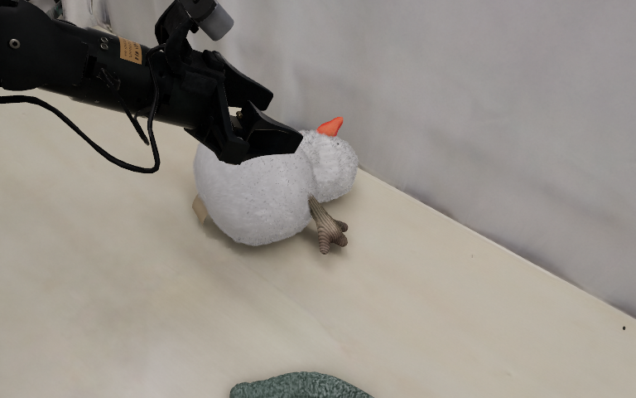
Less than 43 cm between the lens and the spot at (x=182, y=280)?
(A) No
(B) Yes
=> A
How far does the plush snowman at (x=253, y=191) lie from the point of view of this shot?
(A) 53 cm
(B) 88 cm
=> A
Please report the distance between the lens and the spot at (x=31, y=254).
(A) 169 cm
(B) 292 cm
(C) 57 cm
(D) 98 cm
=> C
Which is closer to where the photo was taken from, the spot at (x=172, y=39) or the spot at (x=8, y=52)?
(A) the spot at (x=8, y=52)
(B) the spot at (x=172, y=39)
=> A
